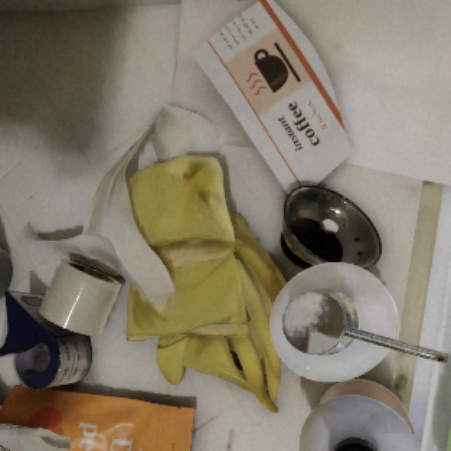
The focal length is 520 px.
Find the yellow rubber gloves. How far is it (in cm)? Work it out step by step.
Pixel: (226, 319)
Edges: (206, 157), (206, 374)
Span in pixels = 374 − 157 = 217 px
Actual span ≈ 17.5 cm
Distance from the camera = focal length × actual span / span in pixels = 520 × 17.5 / 217 = 41.9 cm
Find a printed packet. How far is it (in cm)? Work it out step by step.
Pixel: (303, 105)
Edges: (231, 20), (334, 169)
Span in pixels = √((334 − 231)² + (169 − 20)²) = 181 px
Actual span ≈ 15.6 cm
Distance from the camera = focal length × actual span / span in pixels = 520 × 15.6 / 181 = 44.8 cm
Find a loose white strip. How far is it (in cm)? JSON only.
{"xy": [105, 225], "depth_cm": 42.0}
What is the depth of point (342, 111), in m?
0.425
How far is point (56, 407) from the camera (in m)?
0.465
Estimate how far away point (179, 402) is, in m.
0.451
